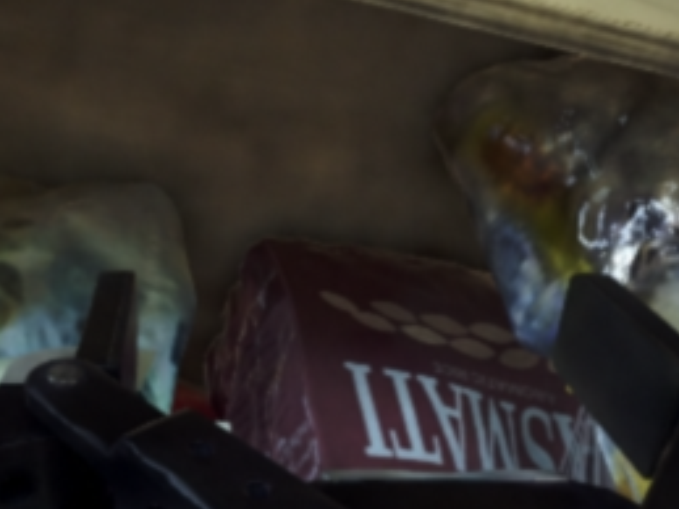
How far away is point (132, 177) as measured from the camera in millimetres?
266

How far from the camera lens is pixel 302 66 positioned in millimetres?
255

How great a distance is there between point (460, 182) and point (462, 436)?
8.4 cm

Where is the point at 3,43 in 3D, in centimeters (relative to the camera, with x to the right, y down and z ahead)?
(-10.2, -6.5, 22.6)

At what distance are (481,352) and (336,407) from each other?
64 mm

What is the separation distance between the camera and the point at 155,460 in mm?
85

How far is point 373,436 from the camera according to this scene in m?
0.227

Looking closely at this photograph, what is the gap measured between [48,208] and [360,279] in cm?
11.0

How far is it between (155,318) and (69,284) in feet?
0.093

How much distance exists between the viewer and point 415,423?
236 millimetres

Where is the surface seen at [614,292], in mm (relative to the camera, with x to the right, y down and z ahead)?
(48, 7, 156)

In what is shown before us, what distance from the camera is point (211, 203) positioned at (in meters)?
0.280

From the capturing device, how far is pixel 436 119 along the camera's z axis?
275mm

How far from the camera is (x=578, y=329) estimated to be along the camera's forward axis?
6.34 inches

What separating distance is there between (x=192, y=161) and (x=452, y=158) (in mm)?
86

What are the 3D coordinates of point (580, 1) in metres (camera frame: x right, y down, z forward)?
(0.046, -0.050, 0.171)

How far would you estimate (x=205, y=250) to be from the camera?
0.959 feet

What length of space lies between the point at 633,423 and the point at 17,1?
0.629 feet
